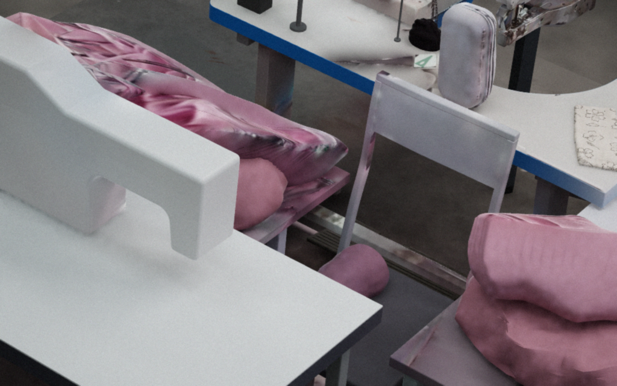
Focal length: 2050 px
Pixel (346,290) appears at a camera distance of 3.99m.
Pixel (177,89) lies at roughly 4.36m from the camera.
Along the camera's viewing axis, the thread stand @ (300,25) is 4.77m out.
